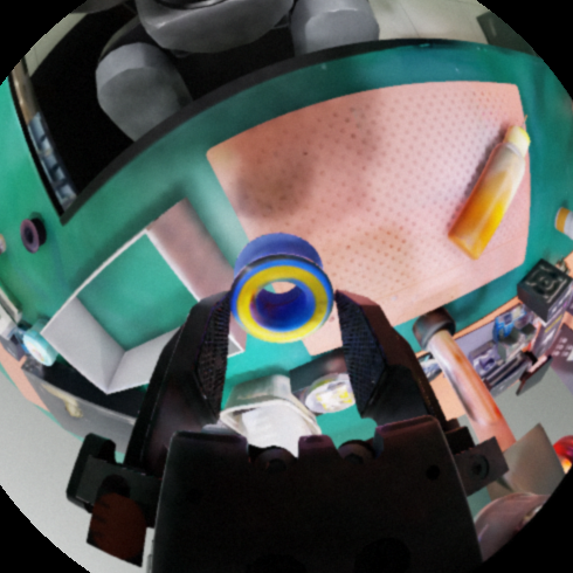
I'd like the distance from the camera to pixel (497,191). 10.9 centimeters.
Ranking pixel (453,372) and the blue spool at (260,266) by distance from the camera, which comes out farther? Pixel (453,372).
When you look at this photo, can you tell me which of the two, the long narrow strip at (63,187) or the white open box at (73,342), is positioned farther away from the camera that took it? The white open box.
What is the depth value of pixel (187,413)? 5.4 centimeters.
depth of the bottle at (497,177) 10.7 centimeters.
Pixel (284,533) is how far from the camera? 1.4 centimeters.
Estimate the camera's range to pixel (50,350). 17.1 centimeters.
Depth to pixel (259,397), please. 20.5 centimeters.
